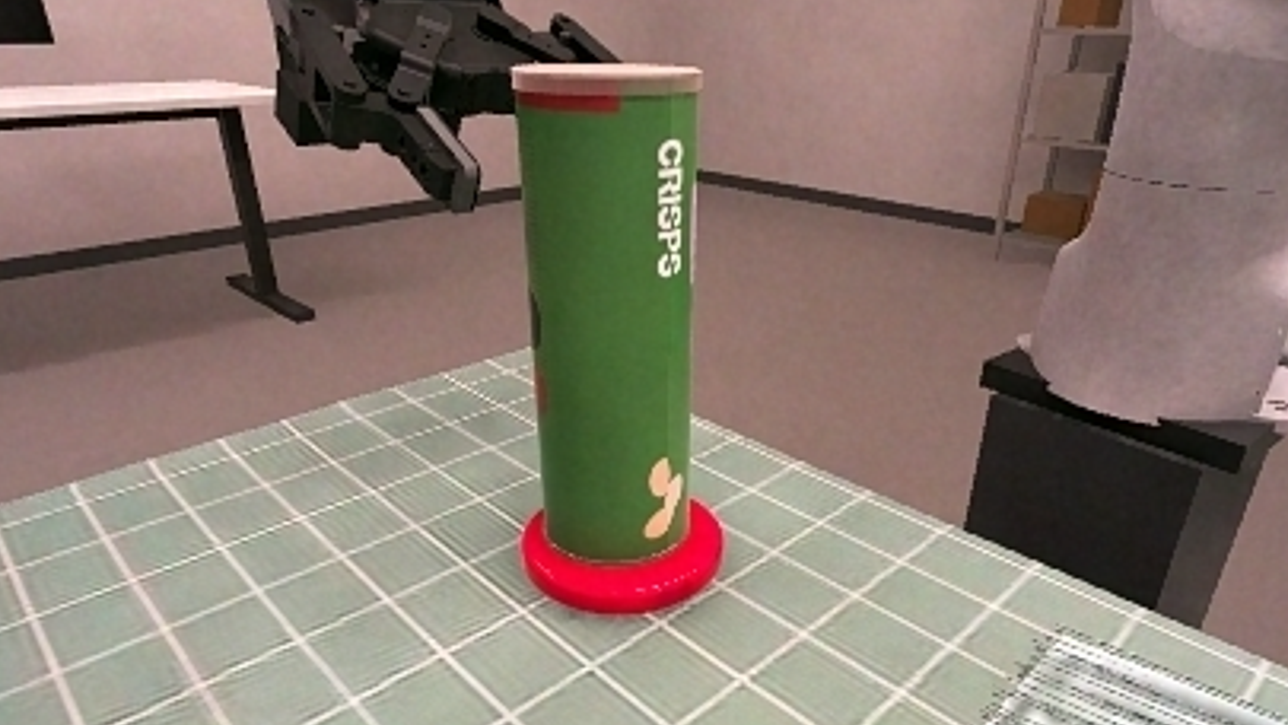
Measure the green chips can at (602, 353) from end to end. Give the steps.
Actual size ≈ 19.1 cm
Opposite edges: (599, 565), (607, 96)
Size in the image = √((607 − 599)² + (565 − 96)²) = 469 px
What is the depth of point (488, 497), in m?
0.45
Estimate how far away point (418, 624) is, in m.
0.35
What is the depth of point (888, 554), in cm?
40.4
